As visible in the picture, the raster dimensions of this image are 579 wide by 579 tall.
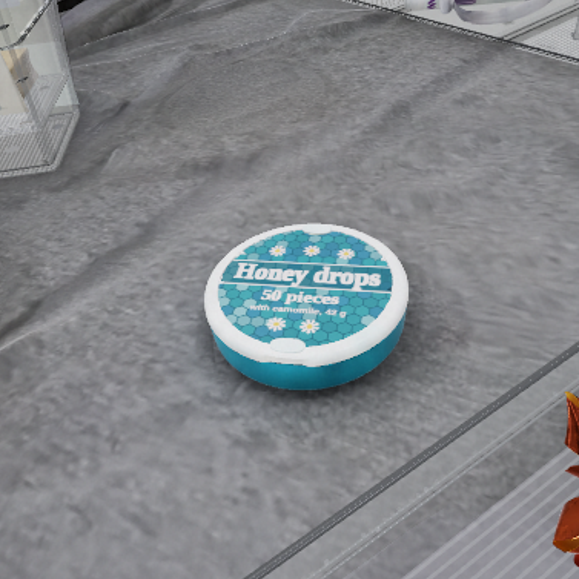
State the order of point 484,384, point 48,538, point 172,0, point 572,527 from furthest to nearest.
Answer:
point 172,0, point 484,384, point 48,538, point 572,527

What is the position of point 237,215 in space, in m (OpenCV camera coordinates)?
(-0.027, -0.037, 0.284)

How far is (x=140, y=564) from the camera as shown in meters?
0.16

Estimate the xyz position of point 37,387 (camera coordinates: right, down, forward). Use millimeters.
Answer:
(-99, 39, 213)

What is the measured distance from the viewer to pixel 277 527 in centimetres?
16.4

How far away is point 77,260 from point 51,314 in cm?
3.7

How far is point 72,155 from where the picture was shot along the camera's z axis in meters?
0.35

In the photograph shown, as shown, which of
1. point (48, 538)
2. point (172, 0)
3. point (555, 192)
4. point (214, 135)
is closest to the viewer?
point (48, 538)

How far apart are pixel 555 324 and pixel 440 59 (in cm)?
26.3

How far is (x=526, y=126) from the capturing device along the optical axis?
0.32 metres

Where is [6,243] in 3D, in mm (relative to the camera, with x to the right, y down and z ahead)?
(-149, -24, 288)

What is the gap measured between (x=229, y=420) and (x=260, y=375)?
1.9 centimetres

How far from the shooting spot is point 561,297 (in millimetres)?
226

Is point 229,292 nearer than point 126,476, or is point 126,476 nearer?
point 126,476

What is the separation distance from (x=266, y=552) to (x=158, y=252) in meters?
0.16

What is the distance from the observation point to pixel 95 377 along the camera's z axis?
214 mm

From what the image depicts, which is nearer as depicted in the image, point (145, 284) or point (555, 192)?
point (145, 284)

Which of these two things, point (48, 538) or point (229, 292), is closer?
point (48, 538)

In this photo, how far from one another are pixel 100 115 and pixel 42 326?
210 mm

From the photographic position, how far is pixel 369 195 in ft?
0.94

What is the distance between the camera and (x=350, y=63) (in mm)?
420

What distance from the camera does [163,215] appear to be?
0.29m

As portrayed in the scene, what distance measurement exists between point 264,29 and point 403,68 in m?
0.15
